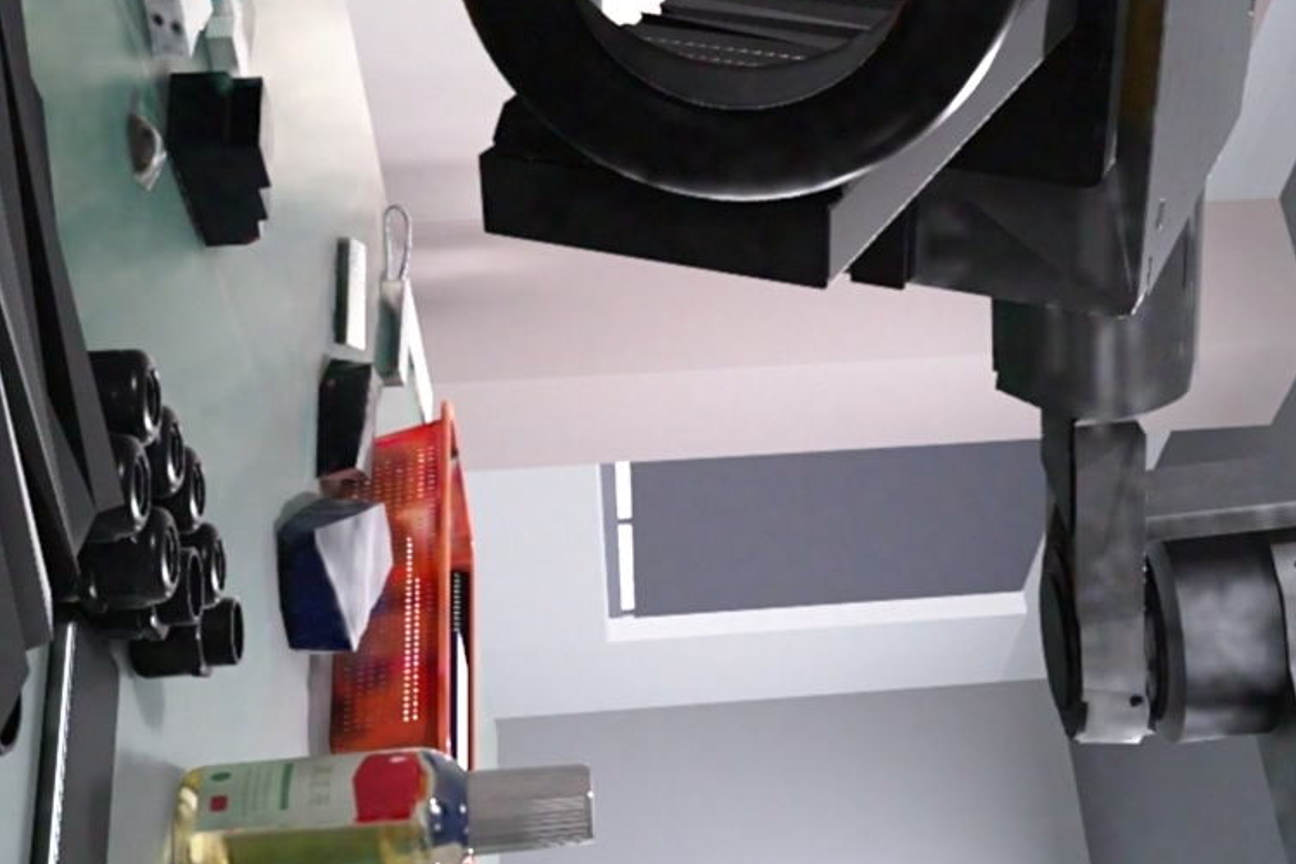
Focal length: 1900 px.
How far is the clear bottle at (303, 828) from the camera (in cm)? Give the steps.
Physical size ≈ 14.2 cm
Edges: (174, 840), (468, 814)
Size in the image = √((468 − 174)² + (840 − 814)²) = 295 px
Depth = focal length × physical size / size in the image = 1900 × 14.2 / 295 = 91.5 cm
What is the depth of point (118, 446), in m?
0.711
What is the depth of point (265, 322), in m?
1.289
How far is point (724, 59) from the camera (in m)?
0.158
